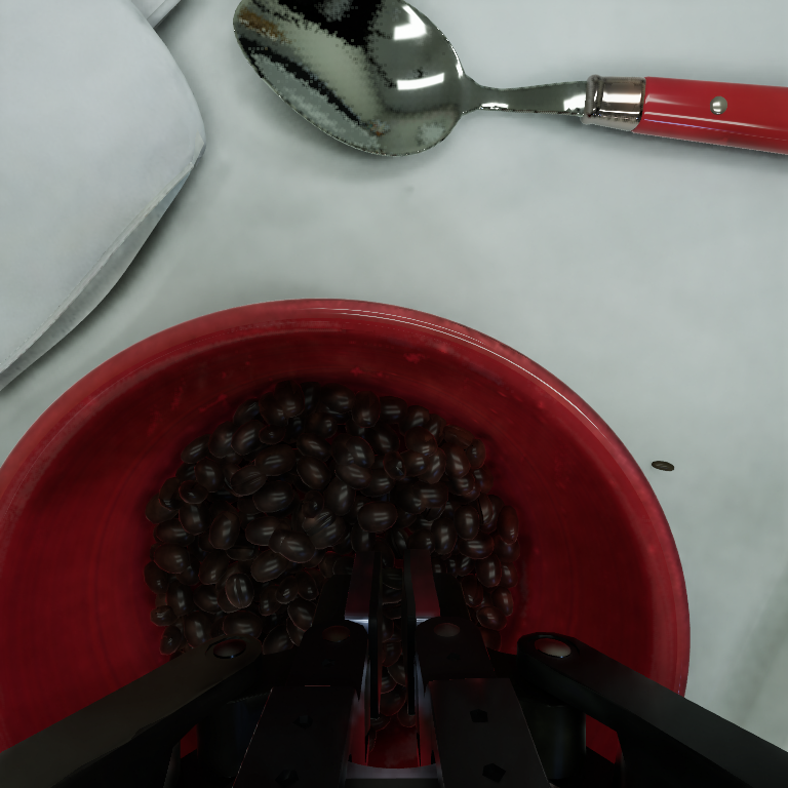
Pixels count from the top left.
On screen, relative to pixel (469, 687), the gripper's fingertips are higher.
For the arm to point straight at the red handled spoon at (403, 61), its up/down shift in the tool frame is 5.5 in up.
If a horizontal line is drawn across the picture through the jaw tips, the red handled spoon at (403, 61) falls above it.
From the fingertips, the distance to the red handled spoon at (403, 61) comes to 5.5 in.
